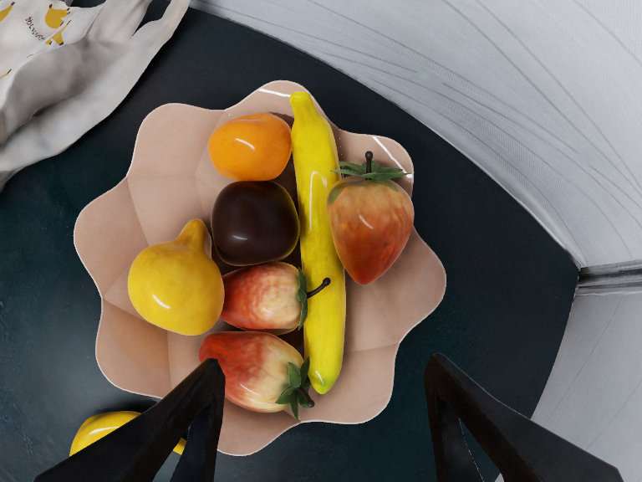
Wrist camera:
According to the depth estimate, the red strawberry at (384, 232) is 16.0 centimeters from the camera.
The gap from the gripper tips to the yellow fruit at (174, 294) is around 9.1 centimeters.
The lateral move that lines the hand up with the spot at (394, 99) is 8.6 centimeters right.
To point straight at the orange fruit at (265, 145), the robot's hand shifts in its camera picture up.
